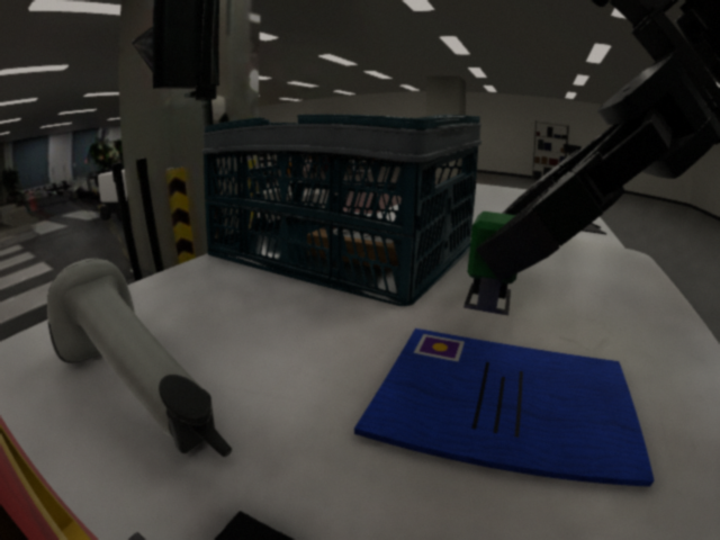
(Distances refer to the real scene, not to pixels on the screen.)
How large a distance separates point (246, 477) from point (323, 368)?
100mm

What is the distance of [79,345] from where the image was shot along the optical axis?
0.208m

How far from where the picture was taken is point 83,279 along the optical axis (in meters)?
0.196

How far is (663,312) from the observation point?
0.299 m

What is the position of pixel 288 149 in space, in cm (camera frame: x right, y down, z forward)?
(-7.0, -11.9, 34.2)

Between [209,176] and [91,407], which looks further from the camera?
[209,176]

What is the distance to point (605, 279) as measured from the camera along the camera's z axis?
39.0 centimetres

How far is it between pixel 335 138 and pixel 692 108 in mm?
280

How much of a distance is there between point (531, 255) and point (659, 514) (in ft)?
0.529

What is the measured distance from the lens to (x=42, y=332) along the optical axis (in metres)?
0.255

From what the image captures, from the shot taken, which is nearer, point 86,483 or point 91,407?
point 86,483

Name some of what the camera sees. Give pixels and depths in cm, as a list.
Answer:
- dark teal crate [435,249]: 38.3 cm
- flat blue rectangle [514,394]: 20.1 cm
- date stamp [482,232]: 22.4 cm

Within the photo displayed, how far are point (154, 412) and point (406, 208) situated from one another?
241 millimetres

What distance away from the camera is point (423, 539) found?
121 millimetres

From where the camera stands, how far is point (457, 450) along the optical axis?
0.162 meters

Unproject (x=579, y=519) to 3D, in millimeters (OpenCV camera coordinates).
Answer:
(100, 113, 117)

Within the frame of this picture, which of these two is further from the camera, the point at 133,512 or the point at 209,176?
the point at 209,176

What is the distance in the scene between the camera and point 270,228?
57.0cm
